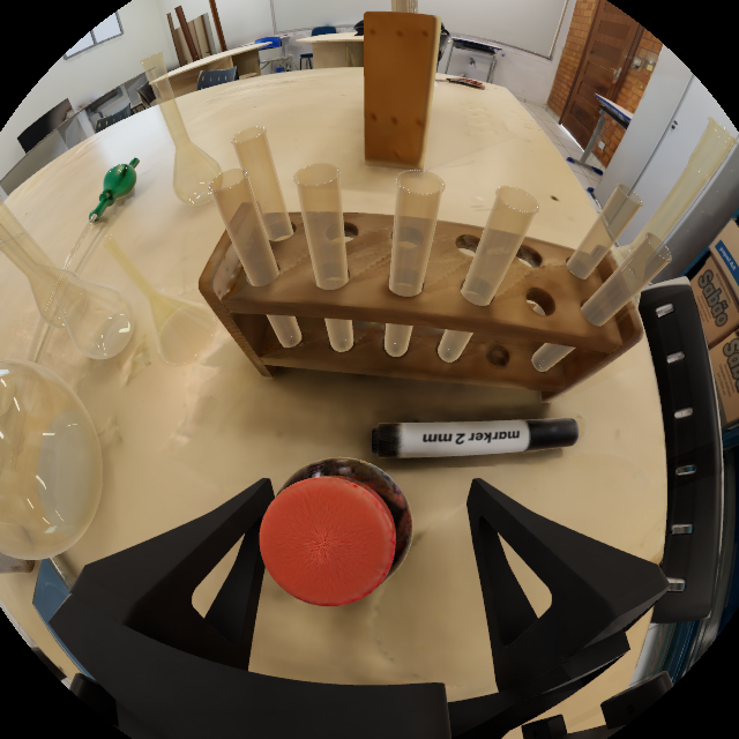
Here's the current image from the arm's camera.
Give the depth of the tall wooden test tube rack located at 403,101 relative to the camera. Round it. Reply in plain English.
Approximately 20 centimetres.
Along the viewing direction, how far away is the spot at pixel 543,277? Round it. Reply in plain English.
That's 11 centimetres.
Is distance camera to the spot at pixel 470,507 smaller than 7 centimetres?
No
